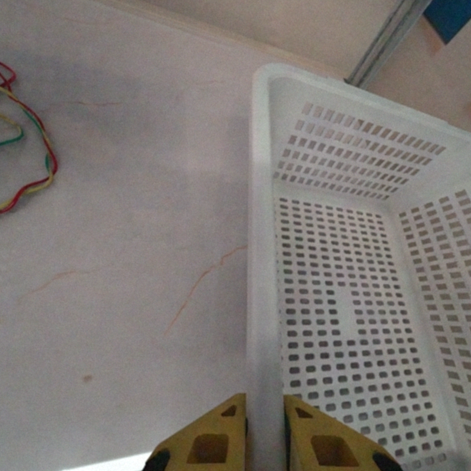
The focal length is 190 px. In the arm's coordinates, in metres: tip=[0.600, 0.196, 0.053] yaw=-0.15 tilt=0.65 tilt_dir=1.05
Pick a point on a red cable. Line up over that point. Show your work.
Red cable: at (2, 211)
Going straight down, the gripper lands at: (228, 356)
Gap right in the image ~ -0.201 m
Gap up in the image ~ 0.118 m
Image right, in the arm's axes = (cos(yaw), sin(yaw)) = (cos(-0.15), sin(-0.15)) = (0.989, -0.149)
Image up, in the arm's axes = (-sin(yaw), cos(yaw)) = (0.149, 0.989)
Move = gap right * image right + gap up * image up = -0.201 * (0.989, -0.149) + 0.118 * (0.149, 0.989) = (-0.181, 0.147) m
Goal = tip + move = (0.600, 0.196) + (-0.181, 0.147) = (0.419, 0.343) m
Distance to move = sqrt((-0.181)**2 + 0.147**2) = 0.233 m
Already lined up (within 0.02 m)? 0.233 >= 0.02, so no
